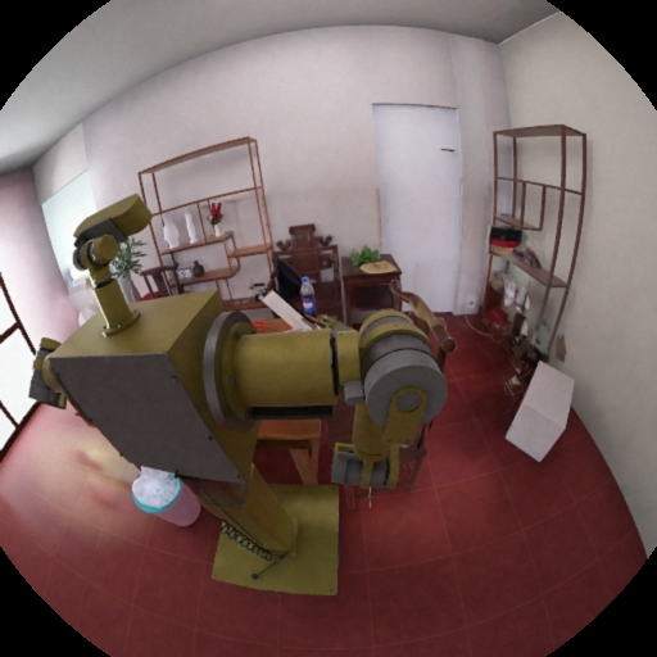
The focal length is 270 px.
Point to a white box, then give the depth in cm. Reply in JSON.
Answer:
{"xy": [529, 431], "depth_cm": 118.1}

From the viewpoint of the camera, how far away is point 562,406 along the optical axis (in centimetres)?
108.0

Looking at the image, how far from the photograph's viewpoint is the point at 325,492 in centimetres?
103.2

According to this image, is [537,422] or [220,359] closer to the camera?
[220,359]

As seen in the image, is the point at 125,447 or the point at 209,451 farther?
the point at 125,447

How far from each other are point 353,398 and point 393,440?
7.9cm

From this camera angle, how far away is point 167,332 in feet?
0.953

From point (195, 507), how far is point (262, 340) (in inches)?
55.26

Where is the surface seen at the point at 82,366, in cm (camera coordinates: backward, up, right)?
(-27.5, -5.5, -35.4)

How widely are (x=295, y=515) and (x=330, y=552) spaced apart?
223 millimetres

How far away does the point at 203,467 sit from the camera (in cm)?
38.7

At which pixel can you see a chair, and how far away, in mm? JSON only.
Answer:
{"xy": [447, 345], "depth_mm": 654}

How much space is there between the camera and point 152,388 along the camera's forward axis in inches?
11.17

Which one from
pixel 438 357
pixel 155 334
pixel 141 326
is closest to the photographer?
pixel 155 334

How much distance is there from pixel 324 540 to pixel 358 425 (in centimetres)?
76.5

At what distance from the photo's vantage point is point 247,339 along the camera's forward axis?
34.7 cm

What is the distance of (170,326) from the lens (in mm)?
304

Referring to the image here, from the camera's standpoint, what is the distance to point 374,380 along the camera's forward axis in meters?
0.277

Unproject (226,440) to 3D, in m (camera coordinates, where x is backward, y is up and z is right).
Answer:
(-0.365, -0.169, -0.153)
